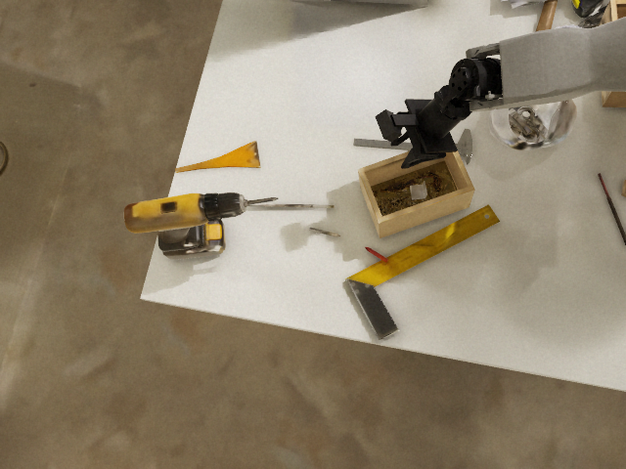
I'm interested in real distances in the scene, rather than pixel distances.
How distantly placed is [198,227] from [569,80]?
2.271 ft

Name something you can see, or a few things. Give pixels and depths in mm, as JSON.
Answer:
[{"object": "try square", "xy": [376, 306], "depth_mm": 1167}, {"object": "yellow cordless drill", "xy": [182, 224], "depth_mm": 1085}, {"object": "orange scraper", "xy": [229, 159], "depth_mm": 1301}]

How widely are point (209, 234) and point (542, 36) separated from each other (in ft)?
2.206

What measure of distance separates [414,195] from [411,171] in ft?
0.177

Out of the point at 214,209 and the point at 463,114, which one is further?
the point at 214,209

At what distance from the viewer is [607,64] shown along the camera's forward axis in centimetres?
84.5

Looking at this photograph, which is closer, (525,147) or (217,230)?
(525,147)

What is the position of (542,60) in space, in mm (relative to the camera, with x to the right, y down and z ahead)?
(315, -240, 881)

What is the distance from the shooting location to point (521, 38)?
2.937 ft

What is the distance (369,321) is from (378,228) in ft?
0.561

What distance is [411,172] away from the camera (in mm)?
1230

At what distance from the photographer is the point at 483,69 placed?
0.939 m

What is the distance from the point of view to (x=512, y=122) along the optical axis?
1246 mm

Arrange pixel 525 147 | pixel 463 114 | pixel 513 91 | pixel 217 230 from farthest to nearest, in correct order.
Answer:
1. pixel 217 230
2. pixel 525 147
3. pixel 463 114
4. pixel 513 91

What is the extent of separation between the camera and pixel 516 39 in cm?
90.0

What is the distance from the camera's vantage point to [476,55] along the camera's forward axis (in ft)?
3.122

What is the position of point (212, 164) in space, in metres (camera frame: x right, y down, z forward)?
(-0.204, -0.142, 1.303)

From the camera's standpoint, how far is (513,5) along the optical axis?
1.297 meters
